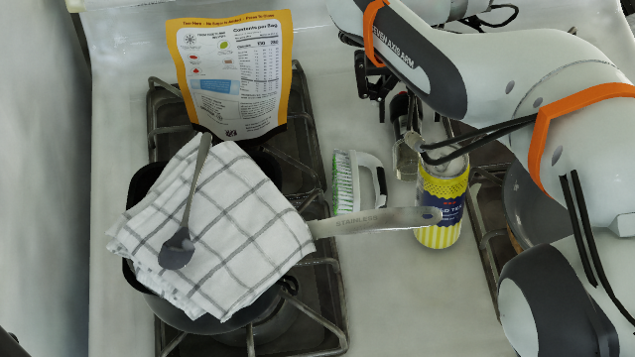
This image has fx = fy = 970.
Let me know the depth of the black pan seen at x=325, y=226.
Close to 102.6 centimetres.
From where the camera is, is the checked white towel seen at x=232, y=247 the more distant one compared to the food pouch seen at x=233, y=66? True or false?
False
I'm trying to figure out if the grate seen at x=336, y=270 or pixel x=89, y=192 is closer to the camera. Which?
The grate seen at x=336, y=270 is closer to the camera.
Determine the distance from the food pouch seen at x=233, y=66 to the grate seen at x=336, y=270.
roughly 26.9 centimetres
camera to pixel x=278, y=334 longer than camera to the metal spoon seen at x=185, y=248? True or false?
True
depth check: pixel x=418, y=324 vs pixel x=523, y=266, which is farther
Pixel x=418, y=324 is deeper.
